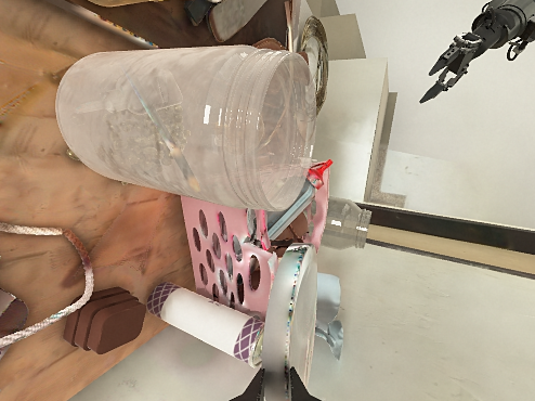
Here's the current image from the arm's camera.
Question: Let me know the depth of the large clear plastic jar seen at <121, 100>. [centimetres]
Answer: 16.9 centimetres

Question: Not the length, the width: how wide is the large clear plastic jar seen at <121, 100>, in centimetres?
Answer: 10.5 centimetres

Question: distance from the large clear plastic jar seen at <121, 100> to the pink plastic basket seen at <260, 296>, in centimetres?
Answer: 25.6 centimetres

Question: Find which of the grey round lid seen at <292, 285> and the pink plastic basket seen at <260, 296> lies farther from the camera.
Answer: the pink plastic basket

